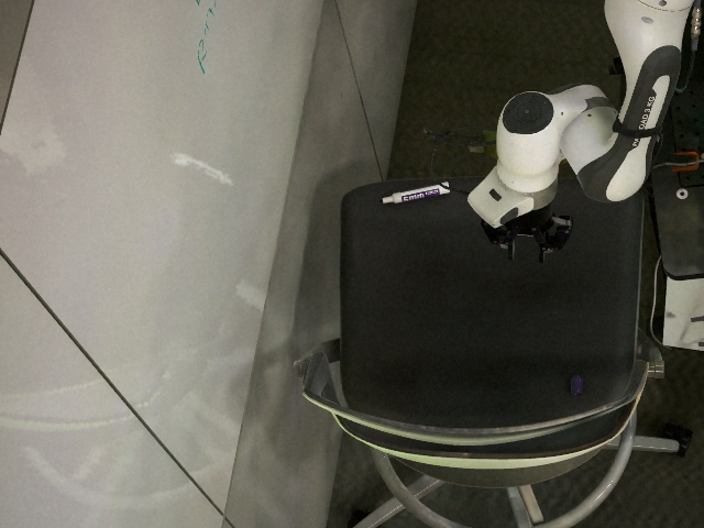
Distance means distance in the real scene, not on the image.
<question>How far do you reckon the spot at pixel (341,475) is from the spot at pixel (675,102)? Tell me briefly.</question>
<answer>My estimate is 108 cm.</answer>
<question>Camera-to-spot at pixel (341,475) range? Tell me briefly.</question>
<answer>The camera is 356 cm from the spot at pixel (341,475).</answer>
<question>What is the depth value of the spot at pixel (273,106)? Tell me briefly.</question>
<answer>I'd say 261 cm.</answer>
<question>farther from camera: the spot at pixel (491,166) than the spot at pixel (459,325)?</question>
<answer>yep</answer>
